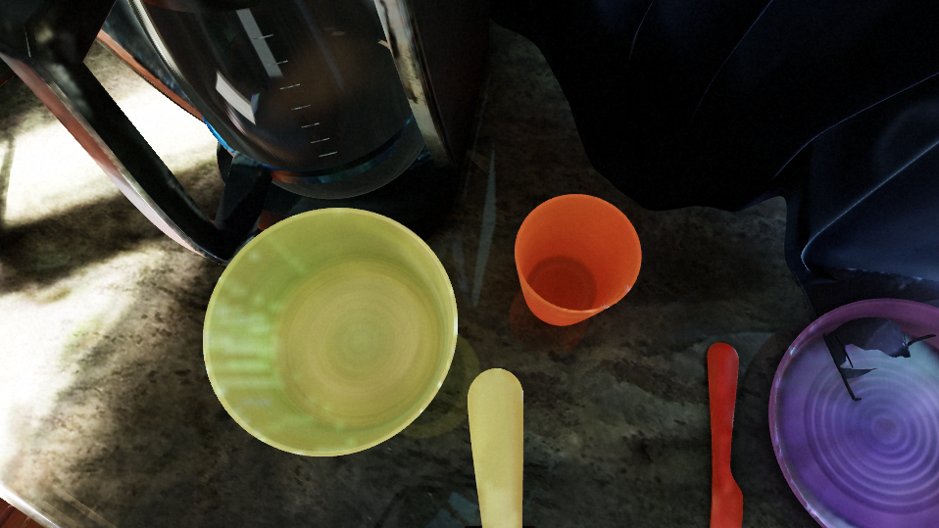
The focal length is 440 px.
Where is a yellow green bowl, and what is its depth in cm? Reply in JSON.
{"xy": [369, 307], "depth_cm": 25.8}
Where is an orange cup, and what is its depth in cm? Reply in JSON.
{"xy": [574, 234], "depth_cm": 31.6}
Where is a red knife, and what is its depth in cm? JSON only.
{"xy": [724, 499], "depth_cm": 31.0}
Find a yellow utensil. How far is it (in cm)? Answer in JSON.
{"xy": [504, 456], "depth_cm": 17.2}
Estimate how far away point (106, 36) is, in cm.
24.1
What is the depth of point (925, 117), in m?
0.269
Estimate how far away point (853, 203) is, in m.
0.303
